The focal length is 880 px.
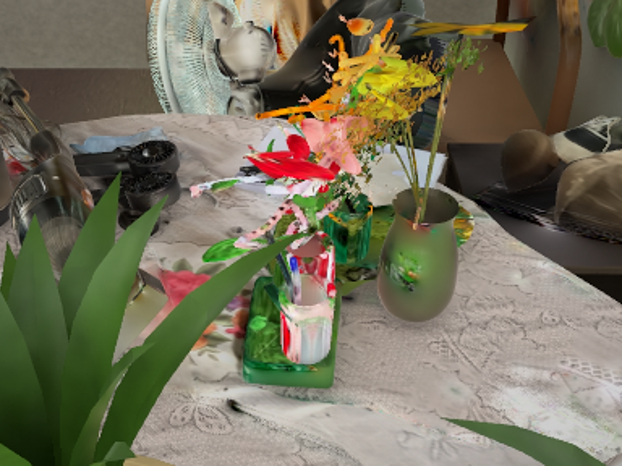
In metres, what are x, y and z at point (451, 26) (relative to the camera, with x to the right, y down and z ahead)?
(0.170, -0.251, 1.084)

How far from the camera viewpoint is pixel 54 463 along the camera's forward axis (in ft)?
1.659

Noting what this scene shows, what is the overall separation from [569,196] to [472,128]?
0.793m

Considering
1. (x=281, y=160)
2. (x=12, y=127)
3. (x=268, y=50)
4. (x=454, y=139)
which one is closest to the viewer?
(x=281, y=160)

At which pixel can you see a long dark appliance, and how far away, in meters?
(55, 169), 1.223 meters

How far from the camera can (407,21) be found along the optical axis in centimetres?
168.4

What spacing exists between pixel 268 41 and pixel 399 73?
0.967 metres

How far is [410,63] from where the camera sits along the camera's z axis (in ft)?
3.290

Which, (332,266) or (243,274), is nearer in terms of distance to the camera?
(243,274)

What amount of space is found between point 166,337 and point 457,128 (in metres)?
2.130

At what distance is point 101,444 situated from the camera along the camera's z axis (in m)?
0.503

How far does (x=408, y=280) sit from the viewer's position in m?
1.077

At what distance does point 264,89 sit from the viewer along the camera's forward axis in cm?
203.3

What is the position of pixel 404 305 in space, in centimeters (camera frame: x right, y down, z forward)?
(11.5, 8.9, 109.8)

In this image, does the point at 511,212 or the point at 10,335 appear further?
the point at 511,212

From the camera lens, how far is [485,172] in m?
1.940

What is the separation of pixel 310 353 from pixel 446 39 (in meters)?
0.881

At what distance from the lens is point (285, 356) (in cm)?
103.2

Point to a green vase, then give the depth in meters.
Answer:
[420, 251], 1.060 meters
